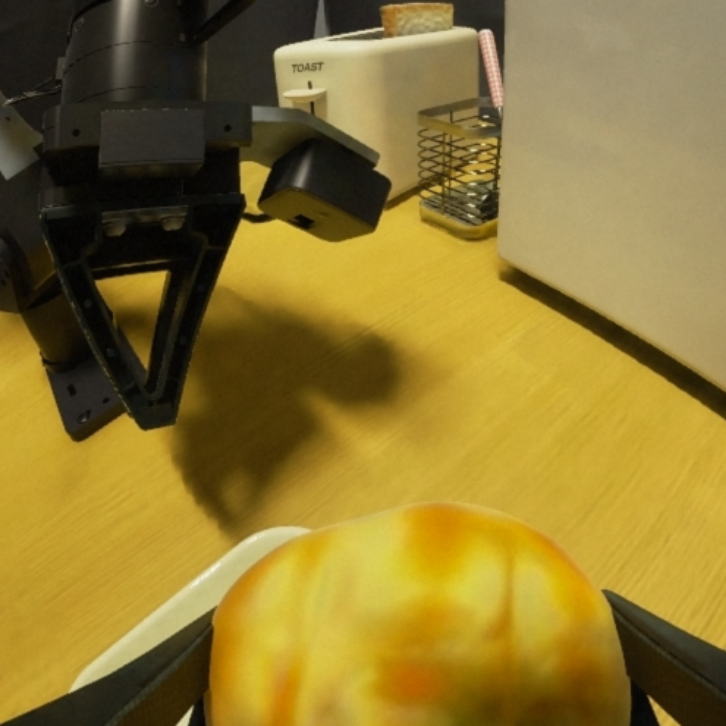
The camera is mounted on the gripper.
1. How far should you strafe to line up with the silver wire basket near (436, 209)? No need to be exact. Answer in a sentence.
In the left-right direction, the silver wire basket is displaced from the claw by 0.04 m right.
2. Along the line the hand is pointing, how far ahead of the fingertips does the silver wire basket lie? No need to be exact. Answer in a sentence.
Moving straight along its axis, the tool tip reaches the level of the silver wire basket after 0.42 m.
